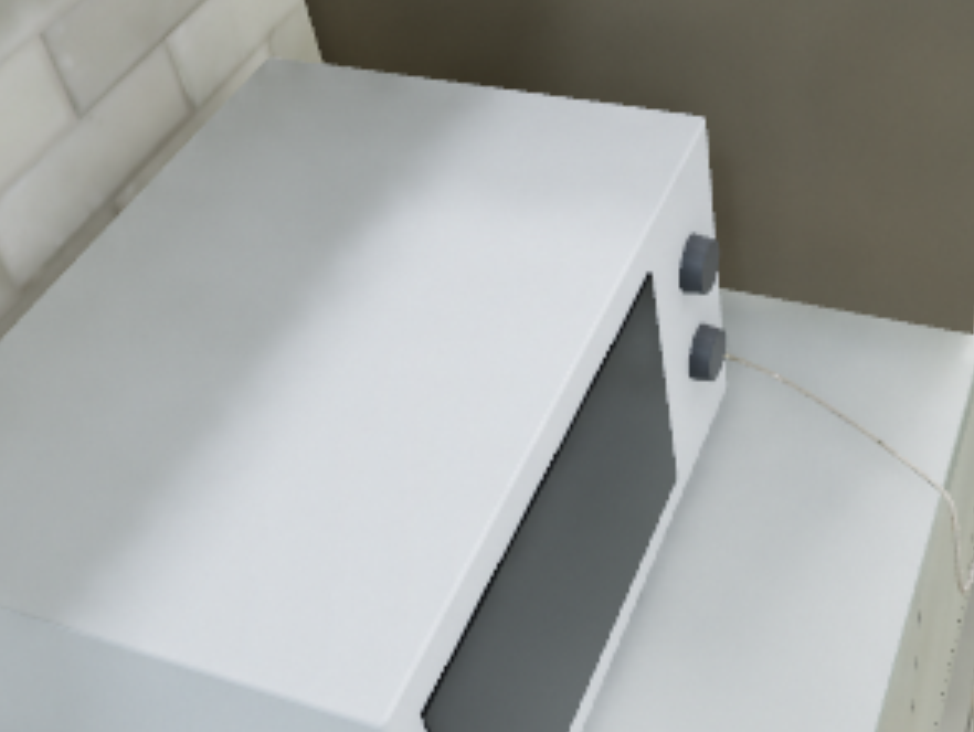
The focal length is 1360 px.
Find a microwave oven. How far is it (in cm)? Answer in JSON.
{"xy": [429, 405], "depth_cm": 76.9}
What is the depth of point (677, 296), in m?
0.947
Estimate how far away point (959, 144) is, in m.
1.028
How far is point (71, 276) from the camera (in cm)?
88.5
